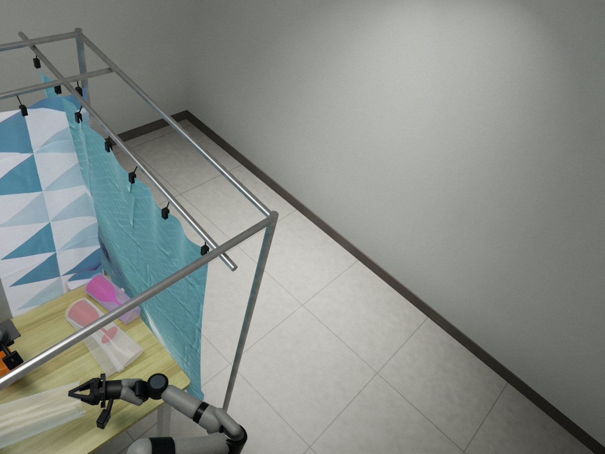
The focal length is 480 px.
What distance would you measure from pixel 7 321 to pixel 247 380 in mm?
1384

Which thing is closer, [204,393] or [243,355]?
[204,393]

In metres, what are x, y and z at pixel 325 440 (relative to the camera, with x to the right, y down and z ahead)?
(0.117, 1.089, 2.476)

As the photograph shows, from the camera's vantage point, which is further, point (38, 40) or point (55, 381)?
point (55, 381)

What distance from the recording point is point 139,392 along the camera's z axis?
1485mm

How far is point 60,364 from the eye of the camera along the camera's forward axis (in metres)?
1.708

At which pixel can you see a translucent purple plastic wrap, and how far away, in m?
(99, 290), 1.848 m

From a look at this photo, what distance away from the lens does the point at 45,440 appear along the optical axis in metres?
1.536

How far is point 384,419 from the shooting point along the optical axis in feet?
8.598

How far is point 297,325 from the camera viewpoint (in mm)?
2907

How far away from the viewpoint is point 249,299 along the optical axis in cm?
137.1

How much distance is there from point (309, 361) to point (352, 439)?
0.471m

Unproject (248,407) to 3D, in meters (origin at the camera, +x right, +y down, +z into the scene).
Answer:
(-0.277, 0.934, 2.503)

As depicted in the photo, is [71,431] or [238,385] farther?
[238,385]

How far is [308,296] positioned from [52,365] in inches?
64.92

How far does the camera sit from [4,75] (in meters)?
2.716

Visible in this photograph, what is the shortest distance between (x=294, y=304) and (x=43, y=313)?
1.510 m

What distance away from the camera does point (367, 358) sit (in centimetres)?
285.6
